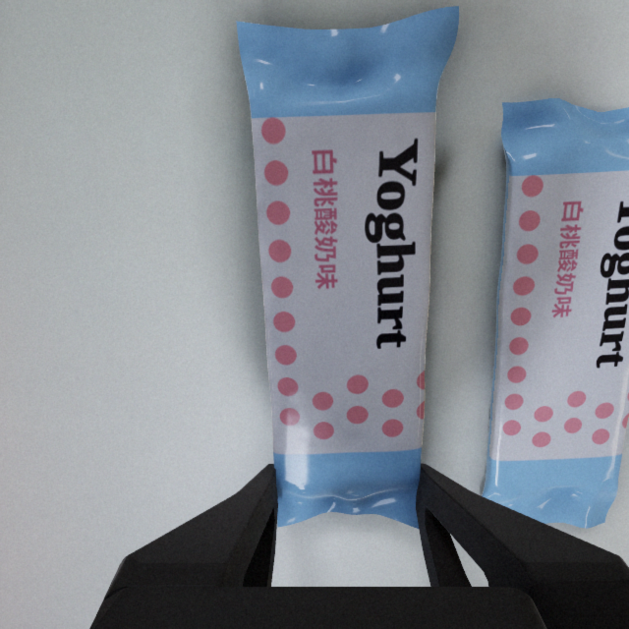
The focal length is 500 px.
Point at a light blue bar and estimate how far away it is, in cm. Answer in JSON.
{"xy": [356, 218], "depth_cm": 12.7}
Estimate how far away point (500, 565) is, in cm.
9.5
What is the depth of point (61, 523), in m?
0.186
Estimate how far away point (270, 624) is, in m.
0.077
